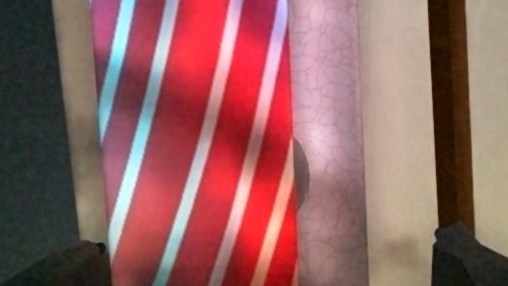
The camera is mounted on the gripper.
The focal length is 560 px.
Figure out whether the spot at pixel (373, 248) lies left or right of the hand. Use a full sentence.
Measured against the claw, the spot at pixel (373, 248) lies right.
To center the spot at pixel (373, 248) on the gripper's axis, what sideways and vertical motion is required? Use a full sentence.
In the gripper's own frame, pointing the fingers straight at the spot at pixel (373, 248) calls for a shift of 2.2cm to the right and 1.1cm down.
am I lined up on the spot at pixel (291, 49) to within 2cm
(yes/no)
no
